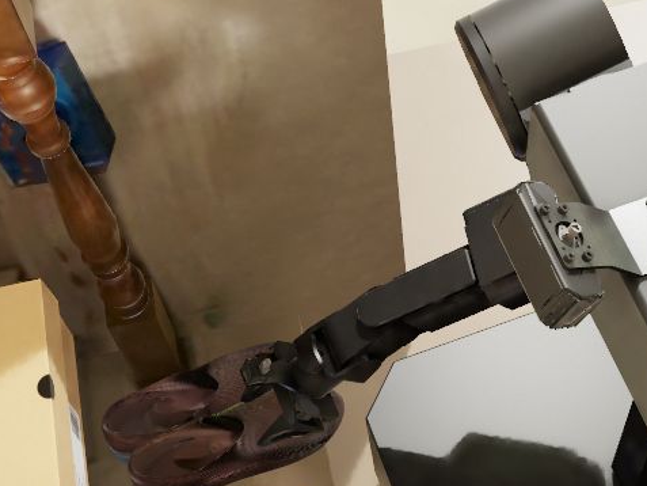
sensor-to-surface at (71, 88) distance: 4.0 ft
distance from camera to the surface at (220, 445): 5.2 ft
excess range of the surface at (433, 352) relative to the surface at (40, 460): 2.0 ft
